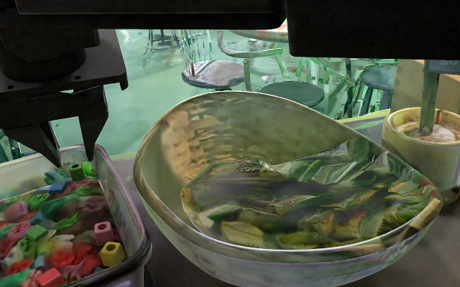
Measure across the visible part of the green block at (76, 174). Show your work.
True size ≈ 1.5 cm
Edges: (74, 163), (78, 180)
Size in the image = √((78 - 74)² + (180 - 163)²) = 17 px
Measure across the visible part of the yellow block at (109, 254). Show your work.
True size ≈ 1.3 cm
Edges: (101, 256), (122, 251)
Size in the image = √((122 - 101)² + (256 - 251)²) = 22 px
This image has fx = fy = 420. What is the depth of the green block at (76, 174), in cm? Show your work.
Distance from the camera = focal length × true size / size in the image = 420 × 1.5 / 17 = 37.1 cm
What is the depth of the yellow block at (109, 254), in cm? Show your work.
Distance from the camera = focal length × true size / size in the image = 420 × 1.3 / 22 = 24.8 cm
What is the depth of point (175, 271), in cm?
33.8
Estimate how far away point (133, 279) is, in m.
0.252
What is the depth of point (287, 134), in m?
0.418
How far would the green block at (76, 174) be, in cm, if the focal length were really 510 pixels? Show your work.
Distance from the camera = focal length × true size / size in the image = 510 × 1.5 / 17 = 45.0 cm
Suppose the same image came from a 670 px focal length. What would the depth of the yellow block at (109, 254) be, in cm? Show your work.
Distance from the camera = focal length × true size / size in the image = 670 × 1.3 / 22 = 39.6 cm
